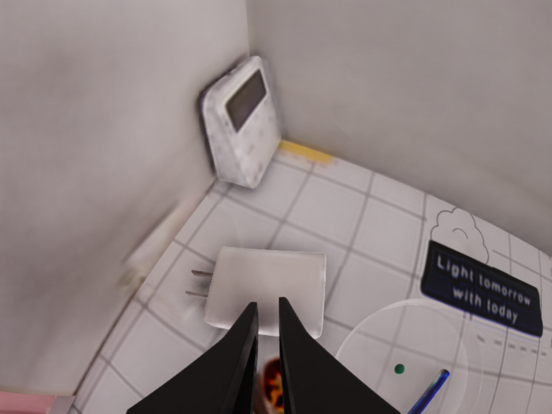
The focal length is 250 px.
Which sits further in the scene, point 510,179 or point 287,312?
point 510,179

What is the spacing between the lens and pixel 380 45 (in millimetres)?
118

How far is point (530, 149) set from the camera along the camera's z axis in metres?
0.104

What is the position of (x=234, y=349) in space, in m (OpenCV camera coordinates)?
(-0.012, 0.041, 0.063)

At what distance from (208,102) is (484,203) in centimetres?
21.7

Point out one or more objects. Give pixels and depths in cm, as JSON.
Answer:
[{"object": "bright blue ink cartridge", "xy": [419, 409], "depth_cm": 9.0}, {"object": "white digital timer", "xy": [242, 118], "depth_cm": 15.5}]

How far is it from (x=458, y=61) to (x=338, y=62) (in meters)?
0.075

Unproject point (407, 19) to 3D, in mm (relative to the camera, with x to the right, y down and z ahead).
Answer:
(72, -102, 97)

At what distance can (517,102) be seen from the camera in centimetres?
9.1

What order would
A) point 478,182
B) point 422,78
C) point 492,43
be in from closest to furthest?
point 492,43, point 422,78, point 478,182

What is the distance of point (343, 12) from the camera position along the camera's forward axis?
0.111 metres

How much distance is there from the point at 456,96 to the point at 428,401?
0.584 ft

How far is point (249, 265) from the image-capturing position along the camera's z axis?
0.411 ft

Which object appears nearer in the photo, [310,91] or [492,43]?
[492,43]

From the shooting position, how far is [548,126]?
0.085 meters

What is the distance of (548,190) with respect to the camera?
109 mm

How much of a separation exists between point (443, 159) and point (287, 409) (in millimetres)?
179

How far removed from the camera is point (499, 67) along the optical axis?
85mm
